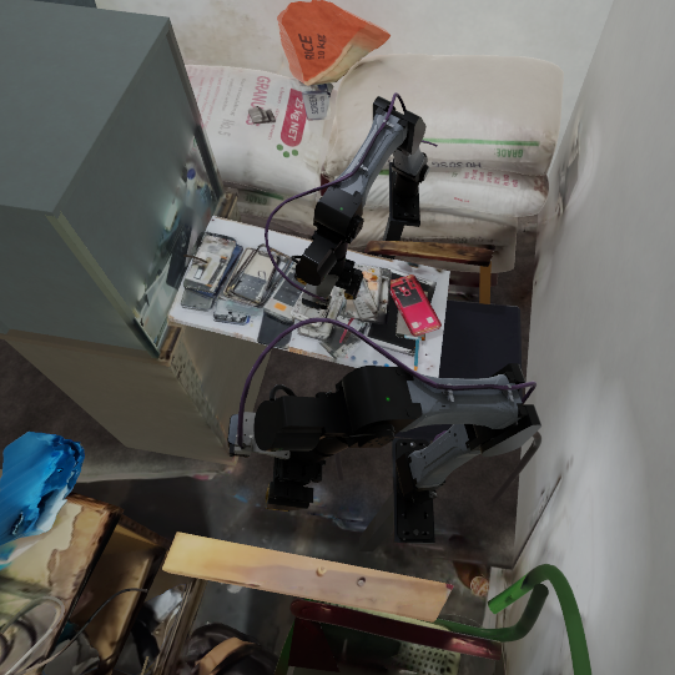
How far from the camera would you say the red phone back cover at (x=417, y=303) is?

132.3 cm

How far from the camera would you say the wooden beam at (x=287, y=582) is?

101.9 cm

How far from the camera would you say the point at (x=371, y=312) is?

126.0 cm

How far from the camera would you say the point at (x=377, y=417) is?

59.9 cm

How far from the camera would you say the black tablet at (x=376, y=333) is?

127.6 cm

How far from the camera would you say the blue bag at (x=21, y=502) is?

103.6 cm

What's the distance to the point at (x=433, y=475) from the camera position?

92.7 cm

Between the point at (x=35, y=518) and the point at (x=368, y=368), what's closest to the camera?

the point at (x=368, y=368)

